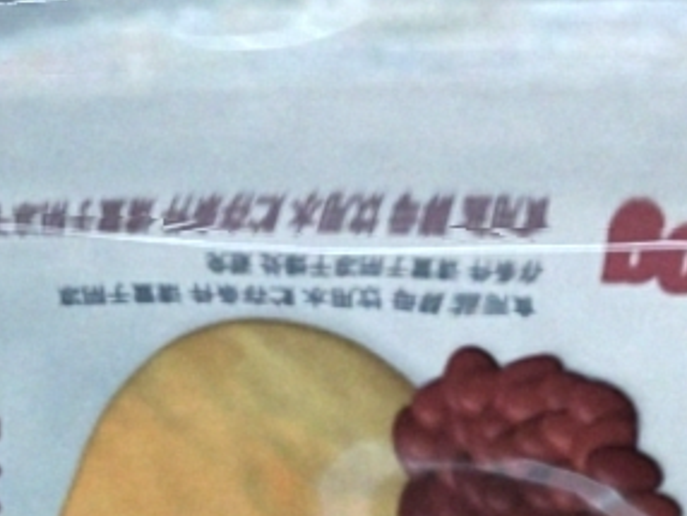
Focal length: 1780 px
(1) What's the distance from my viewpoint to the spot at (520, 291)?
Solution: Around 5.1 inches
(2) The spot at (308, 296) to the spot at (207, 512), how far?
Solution: Around 0.7 inches
(3) Estimate how far from the lens the spot at (301, 270) is.
Solution: Around 5.0 inches
(4) How much is the distance from the spot at (572, 325) to the spot at (520, 291)?
Solution: Around 0.2 inches
(5) depth of the spot at (572, 325)
Solution: Around 5.2 inches
(6) What's the depth to the spot at (207, 512)?
Solution: Around 5.2 inches
